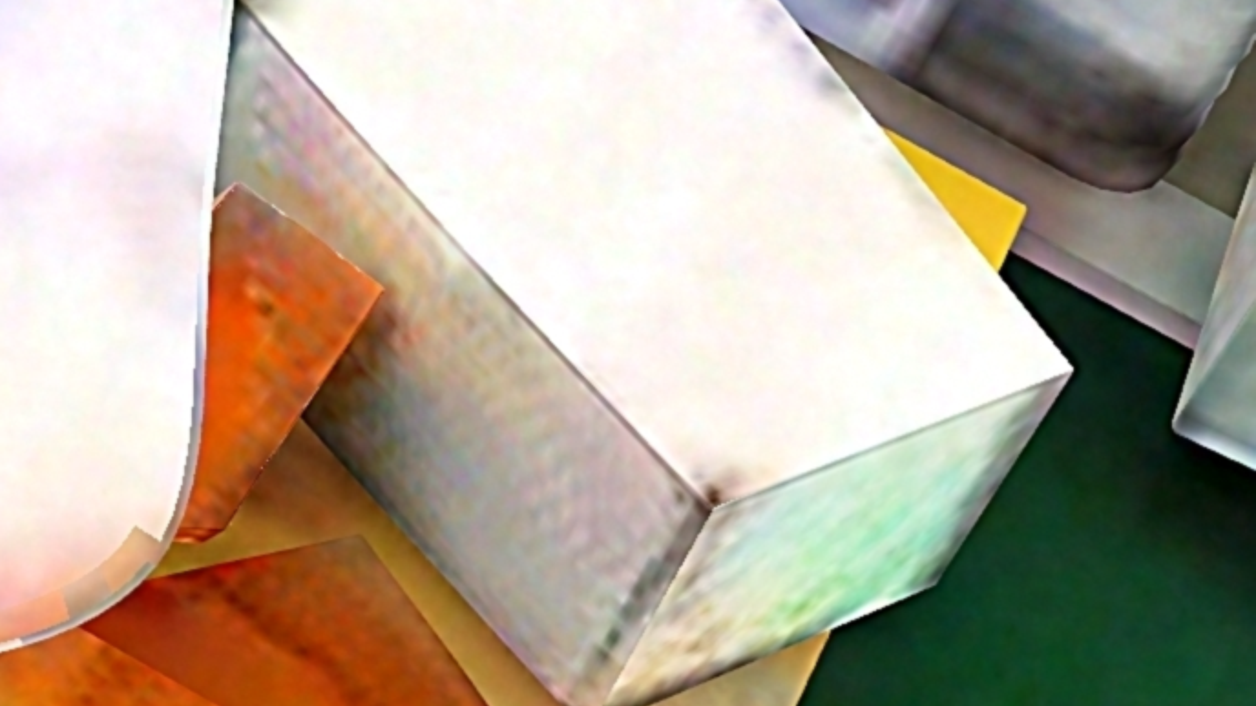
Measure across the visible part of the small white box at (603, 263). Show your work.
Physical size ≈ 11.6 cm
Edges: (347, 469), (838, 76)
Size in the image = √((838 - 347)² + (469 - 76)²) = 629 px
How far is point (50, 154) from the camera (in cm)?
73.8
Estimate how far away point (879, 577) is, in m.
0.866
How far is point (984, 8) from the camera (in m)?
0.973
